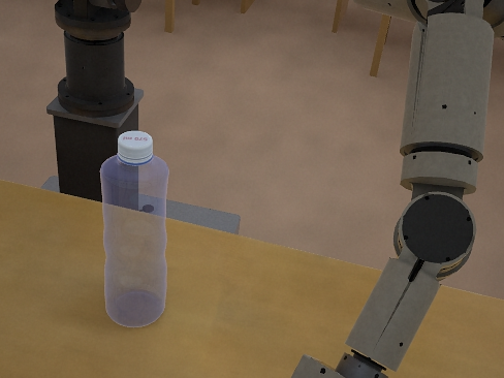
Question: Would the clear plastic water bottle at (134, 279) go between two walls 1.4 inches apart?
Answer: No

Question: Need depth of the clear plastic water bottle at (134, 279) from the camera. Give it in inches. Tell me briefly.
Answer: That's 29.1 inches.

